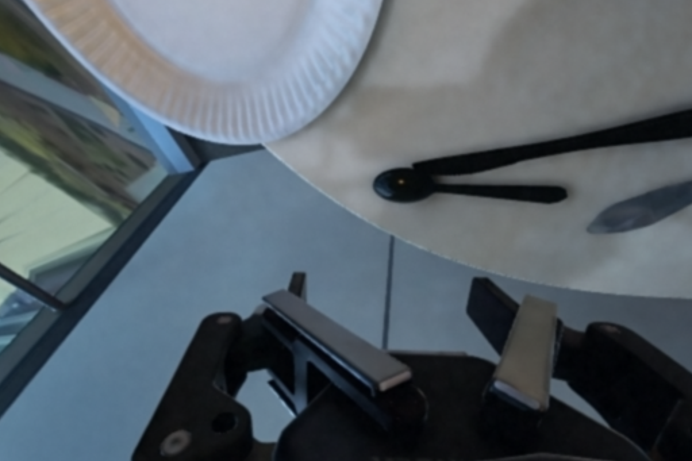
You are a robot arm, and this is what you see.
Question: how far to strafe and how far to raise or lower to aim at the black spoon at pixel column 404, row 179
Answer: 2.9 centimeters to the right and 4.6 centimeters up to line up with the black spoon at pixel column 404, row 179.

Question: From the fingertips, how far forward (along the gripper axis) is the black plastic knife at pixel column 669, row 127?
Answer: Estimated 5.3 centimeters.

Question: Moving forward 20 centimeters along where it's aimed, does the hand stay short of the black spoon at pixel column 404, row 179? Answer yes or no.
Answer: No

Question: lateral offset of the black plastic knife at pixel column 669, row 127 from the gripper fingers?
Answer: Should be 17.9 centimeters to the right.

